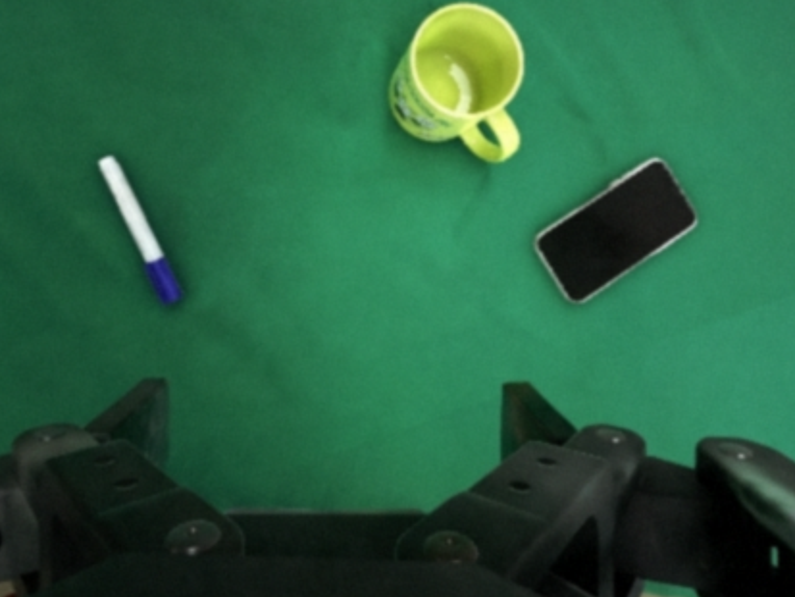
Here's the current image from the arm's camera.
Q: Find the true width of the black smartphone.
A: 73 millimetres.
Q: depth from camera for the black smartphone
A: 505 millimetres.
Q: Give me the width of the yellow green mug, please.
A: 88 millimetres.
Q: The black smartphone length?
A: 149 millimetres.
